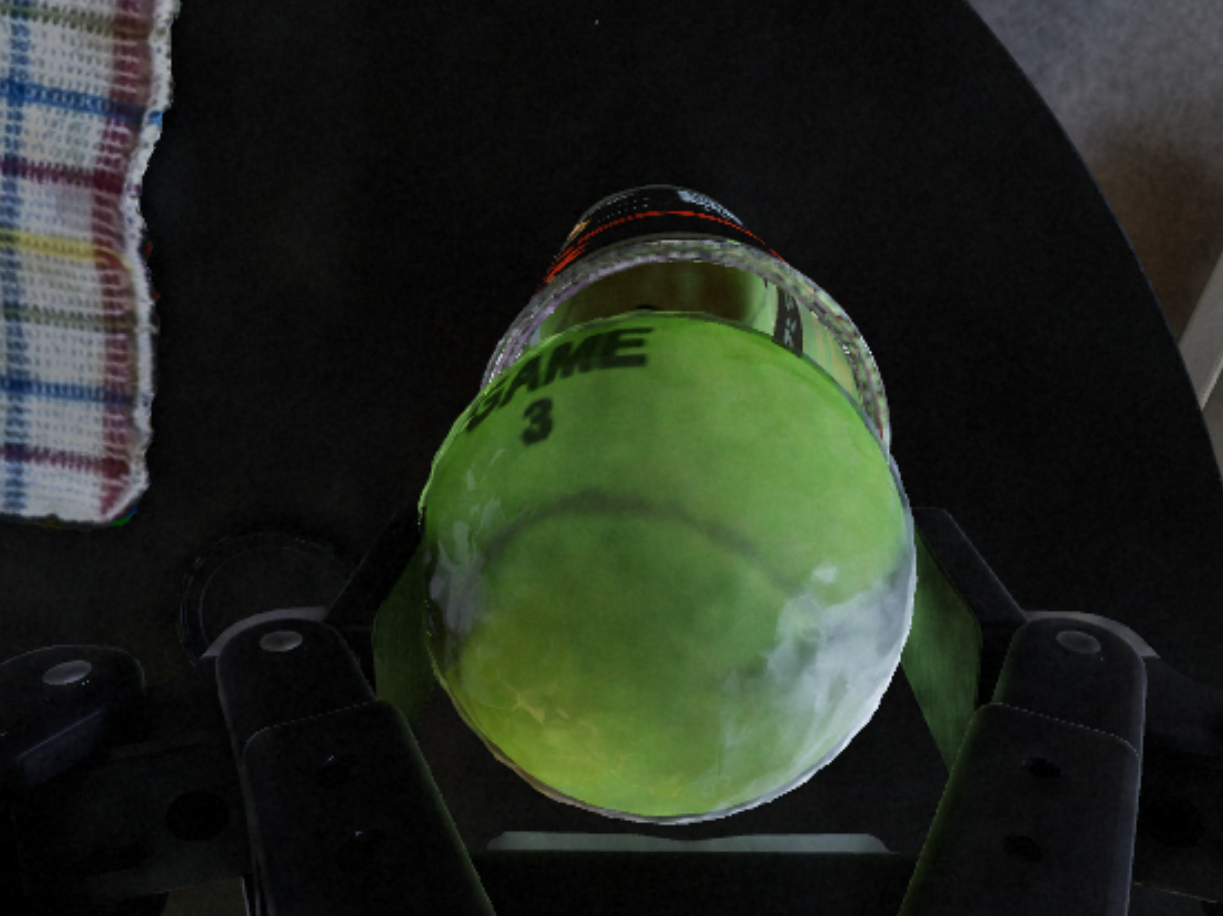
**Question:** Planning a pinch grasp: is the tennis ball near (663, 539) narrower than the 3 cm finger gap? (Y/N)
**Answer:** N

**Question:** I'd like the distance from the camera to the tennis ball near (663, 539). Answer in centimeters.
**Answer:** Roughly 11.2 cm.

